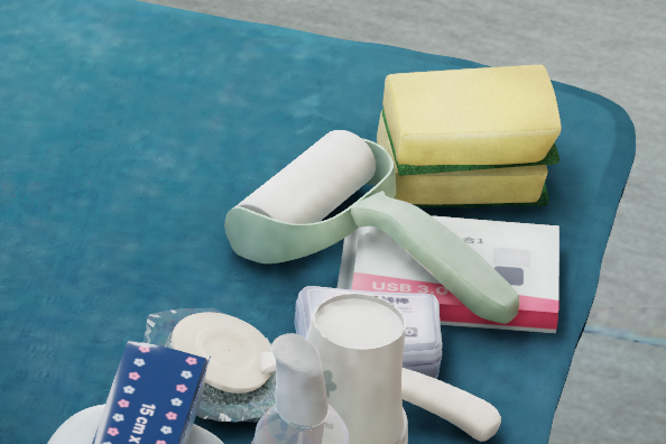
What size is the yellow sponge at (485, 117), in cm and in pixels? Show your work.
Actual size: about 11.4 cm
Endpoints: (385, 125), (558, 112)
Size in the image = sqrt((558 - 385)^2 + (125 - 112)^2) = 173 px
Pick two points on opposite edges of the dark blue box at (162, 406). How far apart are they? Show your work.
Actual size: about 5.2 cm
Endpoints: (111, 389), (194, 418)
Size in the image = sqrt((194 - 111)^2 + (418 - 389)^2) = 88 px
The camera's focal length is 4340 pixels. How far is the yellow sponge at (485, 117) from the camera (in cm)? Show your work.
Distance from the camera = focal length * actual size / size in the image = 4340 * 11.4 / 173 = 286.0 cm
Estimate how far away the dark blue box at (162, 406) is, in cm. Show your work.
Distance from the camera = focal length * actual size / size in the image = 4340 * 5.2 / 88 = 256.5 cm
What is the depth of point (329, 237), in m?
2.787
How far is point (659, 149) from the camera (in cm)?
418.6
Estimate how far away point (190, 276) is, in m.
2.792
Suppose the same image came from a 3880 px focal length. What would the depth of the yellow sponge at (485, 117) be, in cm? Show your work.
Distance from the camera = focal length * actual size / size in the image = 3880 * 11.4 / 173 = 255.7 cm
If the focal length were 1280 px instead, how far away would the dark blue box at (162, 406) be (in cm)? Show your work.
Distance from the camera = focal length * actual size / size in the image = 1280 * 5.2 / 88 = 75.6 cm
